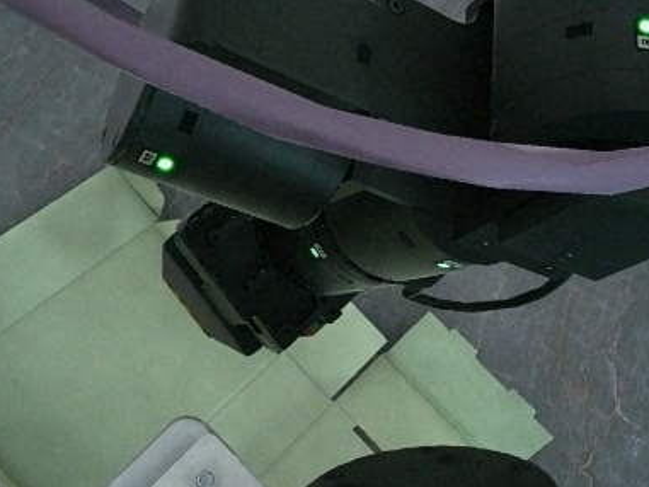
Camera-to-spot at pixel (210, 351) range?
Answer:
Around 45.1cm.
For this image, determine the depth of the spot at pixel (312, 392).
Answer:
That's 45.7cm.
Which sits closer to the camera, the spot at pixel (370, 370) or the spot at pixel (212, 438), in this frame?
Answer:
It's the spot at pixel (212, 438).
Along the viewing direction, how far away is the spot at pixel (292, 166)?
Answer:
Looks like 22.0cm.
